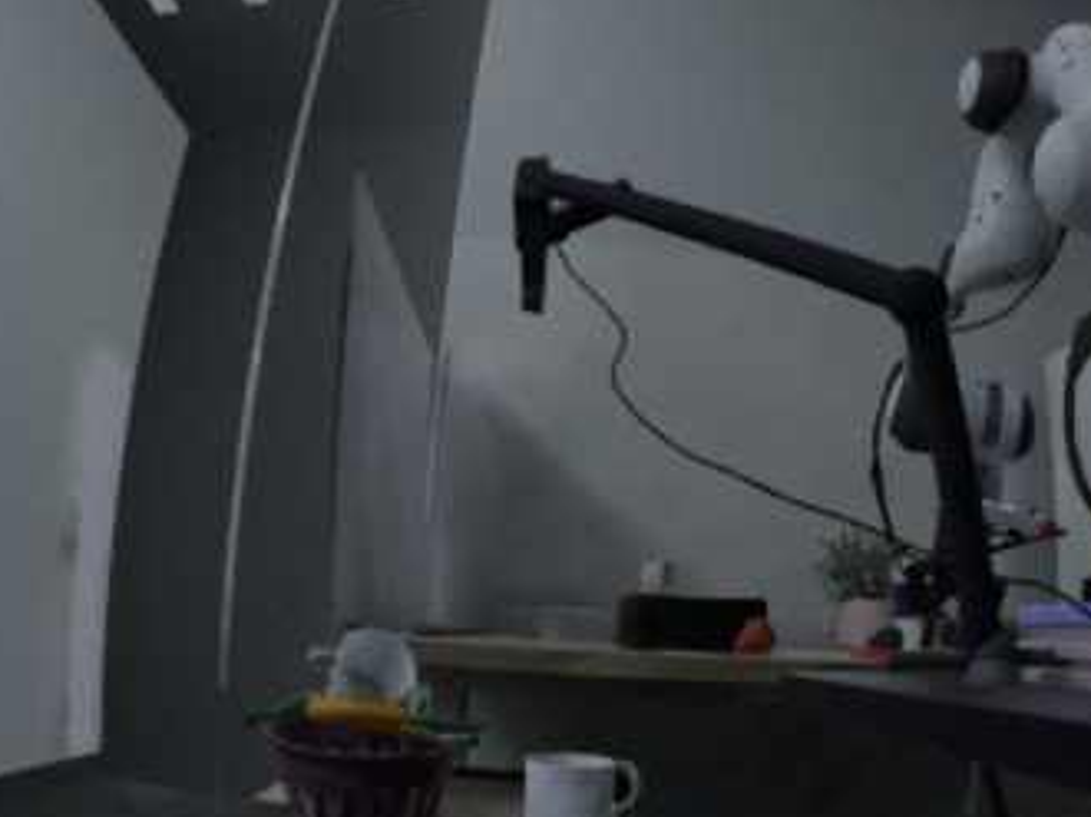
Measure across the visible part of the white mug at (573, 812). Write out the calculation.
Actual size ≈ 7.3 cm
Edges: (525, 812), (617, 812)
Size in pixels = 617 − 525 = 92 px
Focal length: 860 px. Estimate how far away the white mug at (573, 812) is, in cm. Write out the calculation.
Distance = focal length × actual size ÷ size in pixels = 860 × 7.3 ÷ 92 = 68.2 cm
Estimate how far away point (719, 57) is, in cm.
181.3
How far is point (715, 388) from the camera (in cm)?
170.9
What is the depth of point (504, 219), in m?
1.73
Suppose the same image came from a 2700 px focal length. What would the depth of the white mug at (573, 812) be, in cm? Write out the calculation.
Distance = focal length × actual size ÷ size in pixels = 2700 × 7.3 ÷ 92 = 214.2 cm
